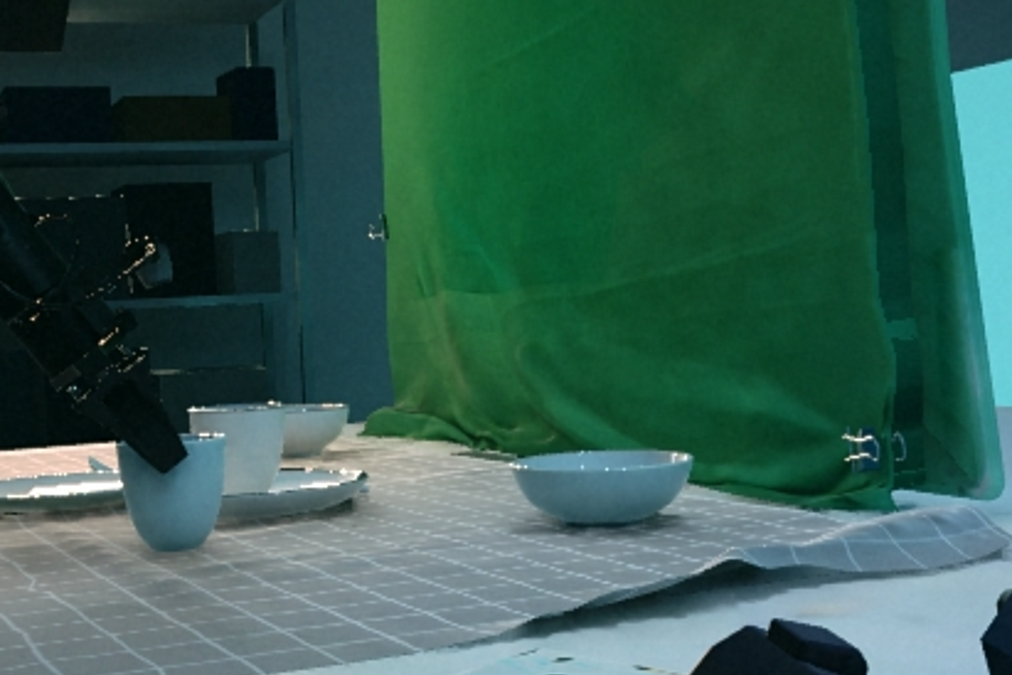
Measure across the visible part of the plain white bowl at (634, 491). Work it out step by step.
Physical span ≈ 10.9 cm
Opposite edges: (522, 490), (682, 490)
Apparent span = 682 − 522 = 160 px
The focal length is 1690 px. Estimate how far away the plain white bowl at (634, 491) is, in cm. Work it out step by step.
Depth = focal length × physical span / apparent span = 1690 × 10.9 / 160 = 115.1 cm
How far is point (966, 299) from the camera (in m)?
1.118
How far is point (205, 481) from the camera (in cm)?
113.3
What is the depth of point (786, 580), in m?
0.918
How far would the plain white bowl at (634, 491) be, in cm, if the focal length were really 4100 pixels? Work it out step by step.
Depth = focal length × physical span / apparent span = 4100 × 10.9 / 160 = 279.3 cm
